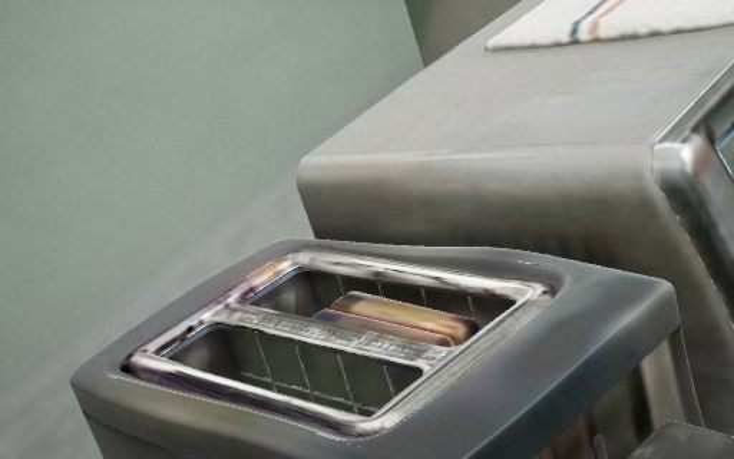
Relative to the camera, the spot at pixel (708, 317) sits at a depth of 0.48 m.
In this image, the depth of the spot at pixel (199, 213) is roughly 0.87 m.
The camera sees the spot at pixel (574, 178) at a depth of 0.49 m.
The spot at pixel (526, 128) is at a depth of 0.53 m.
